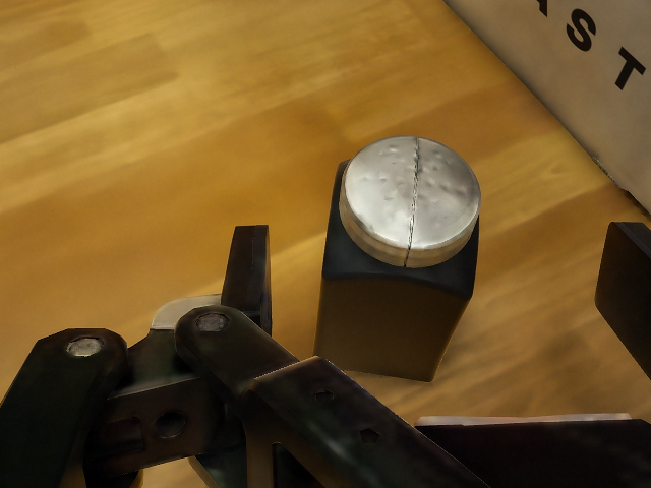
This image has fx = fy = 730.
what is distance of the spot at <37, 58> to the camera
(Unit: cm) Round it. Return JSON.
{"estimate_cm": 26}
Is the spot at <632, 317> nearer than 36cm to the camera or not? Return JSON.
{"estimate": true}
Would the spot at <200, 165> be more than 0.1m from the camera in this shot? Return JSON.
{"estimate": true}
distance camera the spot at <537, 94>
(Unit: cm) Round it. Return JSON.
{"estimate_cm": 26}
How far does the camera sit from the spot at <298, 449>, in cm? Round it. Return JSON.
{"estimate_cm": 9}
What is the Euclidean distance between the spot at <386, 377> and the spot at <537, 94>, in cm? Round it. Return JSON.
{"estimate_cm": 12}
